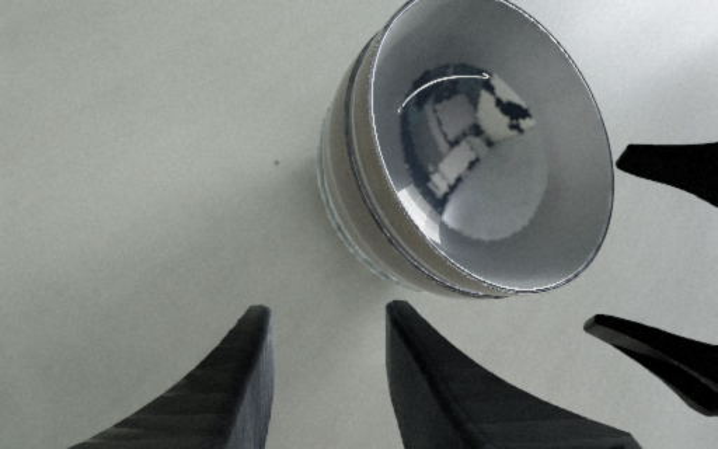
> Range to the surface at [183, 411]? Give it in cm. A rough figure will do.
I'd say 8 centimetres.
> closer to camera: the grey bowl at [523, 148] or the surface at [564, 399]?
The grey bowl at [523, 148], by the look of it.
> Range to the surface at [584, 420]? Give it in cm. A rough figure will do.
7 centimetres from the camera.
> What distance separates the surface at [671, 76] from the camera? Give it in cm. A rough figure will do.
Looks like 48 centimetres.
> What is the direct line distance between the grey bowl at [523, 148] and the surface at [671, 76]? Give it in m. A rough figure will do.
Roughly 0.31 metres in a straight line.
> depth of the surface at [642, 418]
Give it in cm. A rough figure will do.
Somewhere near 37 centimetres.
